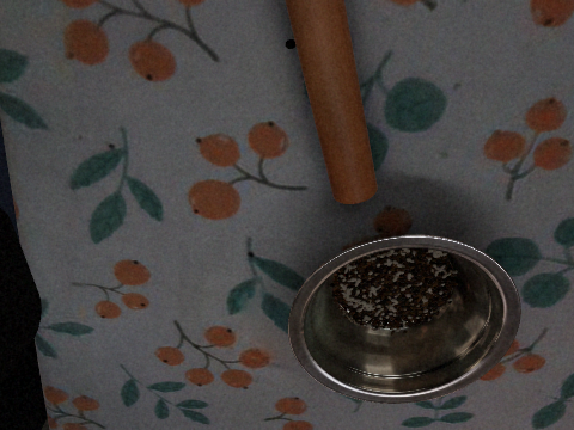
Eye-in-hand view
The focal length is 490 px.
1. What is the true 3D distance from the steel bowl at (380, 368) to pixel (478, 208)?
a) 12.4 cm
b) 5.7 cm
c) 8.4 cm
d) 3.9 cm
a
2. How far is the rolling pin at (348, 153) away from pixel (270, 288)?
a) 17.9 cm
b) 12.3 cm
b
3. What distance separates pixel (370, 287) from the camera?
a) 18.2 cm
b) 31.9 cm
b
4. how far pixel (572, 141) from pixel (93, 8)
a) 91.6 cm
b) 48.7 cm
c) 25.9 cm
c
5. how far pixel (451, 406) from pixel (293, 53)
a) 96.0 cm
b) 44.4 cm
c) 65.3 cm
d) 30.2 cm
d
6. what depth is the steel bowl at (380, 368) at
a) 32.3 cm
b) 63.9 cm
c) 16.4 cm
a
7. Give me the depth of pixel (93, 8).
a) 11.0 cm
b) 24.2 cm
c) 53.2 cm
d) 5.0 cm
b
